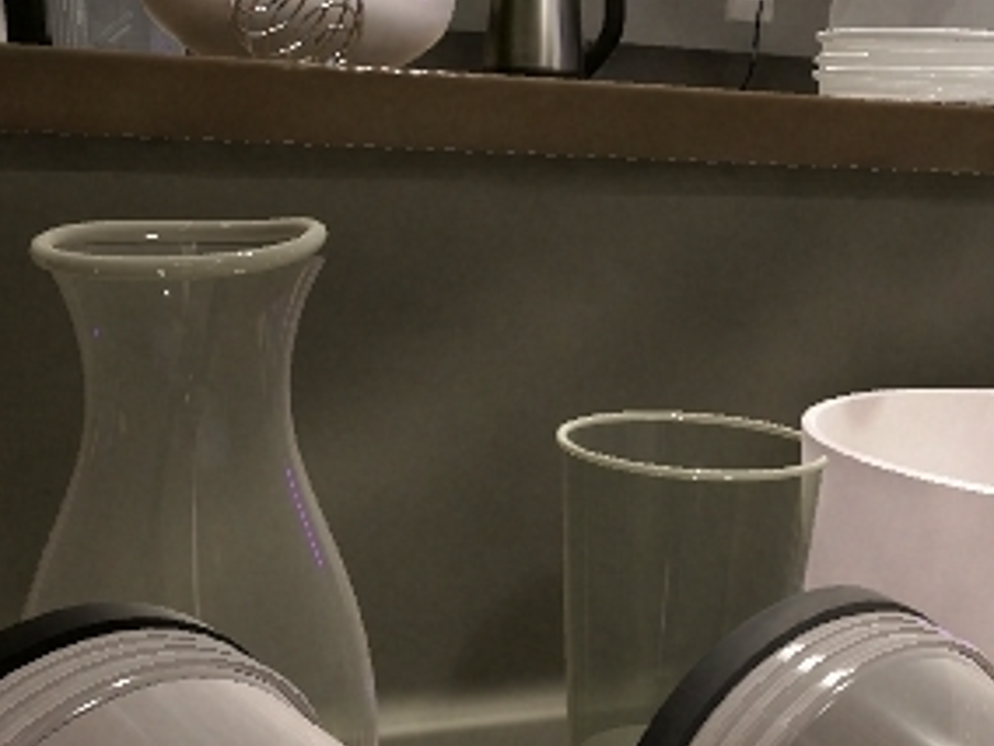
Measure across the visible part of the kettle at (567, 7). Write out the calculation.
True size: about 16.9 cm
Edges: (490, 2), (625, 12)
Size in pixels = sqrt((625 - 490)^2 + (12 - 2)^2) = 135 px
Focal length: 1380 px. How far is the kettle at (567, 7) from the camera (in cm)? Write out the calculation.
Depth = focal length * true size / size in pixels = 1380 * 16.9 / 135 = 172.8 cm
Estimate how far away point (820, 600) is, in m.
0.26
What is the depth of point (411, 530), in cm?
40.8
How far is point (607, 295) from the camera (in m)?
0.41
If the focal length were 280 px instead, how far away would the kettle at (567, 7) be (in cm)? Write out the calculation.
Depth = focal length * true size / size in pixels = 280 * 16.9 / 135 = 35.1 cm
